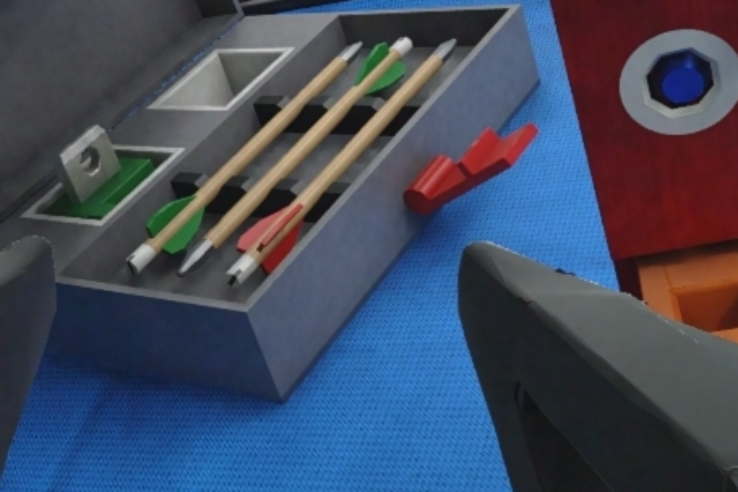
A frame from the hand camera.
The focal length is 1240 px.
To be in line with the green arrow @ x=171, y=239, the fingertips should slide 40 millimeters to the left.
The fingertips would draw even with the red arrow @ x=263, y=249 after a forward move of 266 millimeters.
In the gripper's frame, pixel x=296, y=405 sits relative to its pointing line, up or down, at 215 millimeters down.
To be level with the green arrow @ x=171, y=239, the gripper must still advance 300 millimeters.
In the pointing direction, the distance still to close between the jaws and pixel x=296, y=405 is 218 millimeters.
